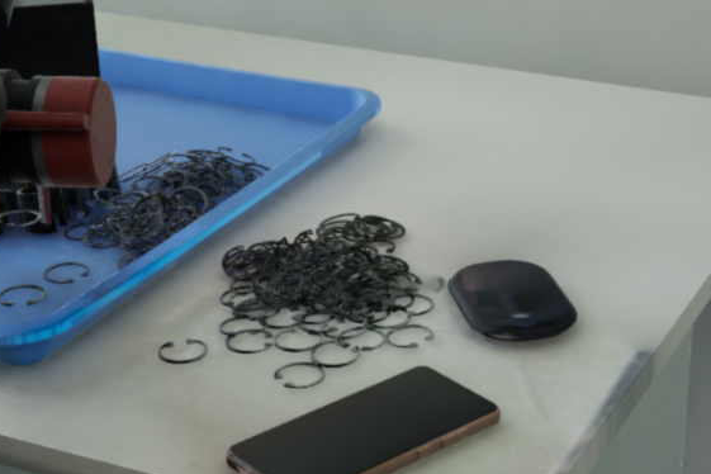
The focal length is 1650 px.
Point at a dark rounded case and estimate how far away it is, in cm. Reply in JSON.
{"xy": [494, 298], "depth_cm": 120.5}
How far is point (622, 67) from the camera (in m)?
1.723
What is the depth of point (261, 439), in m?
1.040
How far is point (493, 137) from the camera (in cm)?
152.6
